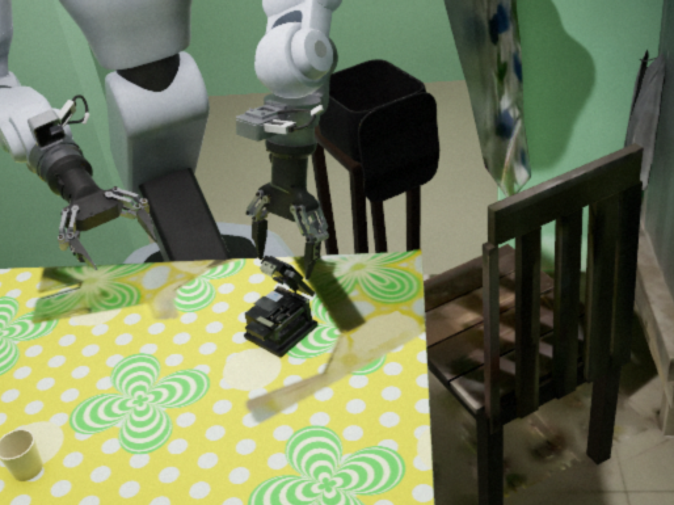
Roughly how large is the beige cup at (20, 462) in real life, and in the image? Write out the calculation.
Real size ~ 6.7 cm
Edges: (10, 431), (27, 481)
Size in the image = sqrt((27 - 10)**2 + (481 - 431)**2) = 53 px
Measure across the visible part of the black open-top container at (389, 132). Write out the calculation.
Real size ~ 27.9 cm
Edges: (344, 69), (425, 183)
Size in the image = sqrt((425 - 344)**2 + (183 - 69)**2) = 140 px
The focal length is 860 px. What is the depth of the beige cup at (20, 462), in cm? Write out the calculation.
Depth = focal length * real size / size in the image = 860 * 6.7 / 53 = 108.7 cm
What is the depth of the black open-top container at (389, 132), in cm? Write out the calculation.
Depth = focal length * real size / size in the image = 860 * 27.9 / 140 = 171.4 cm
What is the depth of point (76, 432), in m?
1.170
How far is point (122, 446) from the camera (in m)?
1.139
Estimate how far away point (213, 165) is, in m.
3.024
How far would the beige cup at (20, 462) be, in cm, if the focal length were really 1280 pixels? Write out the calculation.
Depth = focal length * real size / size in the image = 1280 * 6.7 / 53 = 161.8 cm
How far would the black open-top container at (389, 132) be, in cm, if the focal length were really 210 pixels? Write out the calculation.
Depth = focal length * real size / size in the image = 210 * 27.9 / 140 = 41.9 cm
